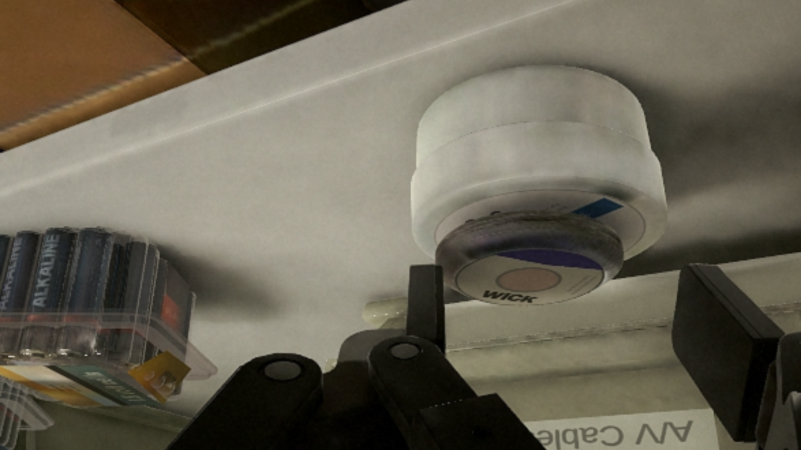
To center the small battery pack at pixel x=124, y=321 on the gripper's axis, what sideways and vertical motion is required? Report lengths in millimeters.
Left by 120 millimetres, then down by 27 millimetres
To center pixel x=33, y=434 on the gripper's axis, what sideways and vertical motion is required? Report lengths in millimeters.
Left by 256 millimetres, then down by 177 millimetres
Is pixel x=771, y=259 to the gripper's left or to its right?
Right
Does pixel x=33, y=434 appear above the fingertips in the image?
No
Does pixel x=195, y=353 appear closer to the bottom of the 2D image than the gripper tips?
Yes
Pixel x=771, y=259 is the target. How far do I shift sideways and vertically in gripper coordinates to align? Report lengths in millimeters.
Right by 86 millimetres, then down by 21 millimetres
